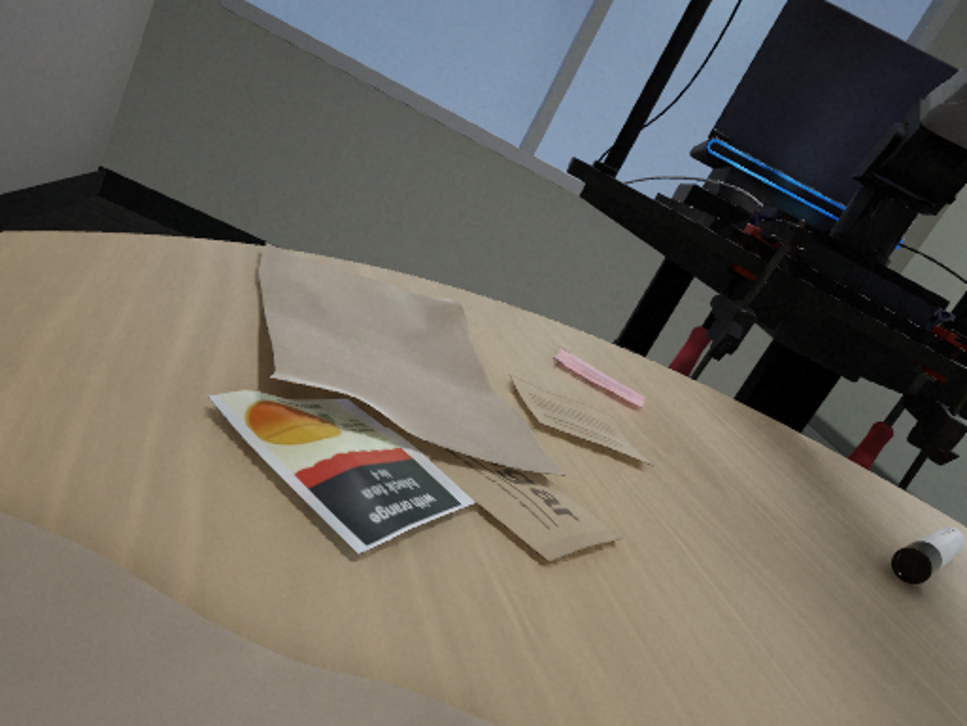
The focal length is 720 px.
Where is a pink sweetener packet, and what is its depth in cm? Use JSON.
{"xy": [599, 380], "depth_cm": 42.6}
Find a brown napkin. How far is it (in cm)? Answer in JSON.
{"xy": [312, 333], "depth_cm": 27.5}
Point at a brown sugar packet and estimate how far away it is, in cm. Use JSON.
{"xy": [603, 428], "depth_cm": 34.8}
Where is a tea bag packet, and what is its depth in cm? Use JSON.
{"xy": [376, 469], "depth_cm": 20.0}
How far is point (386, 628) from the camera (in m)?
0.156
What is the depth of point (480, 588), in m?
0.186
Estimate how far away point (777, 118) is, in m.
1.122
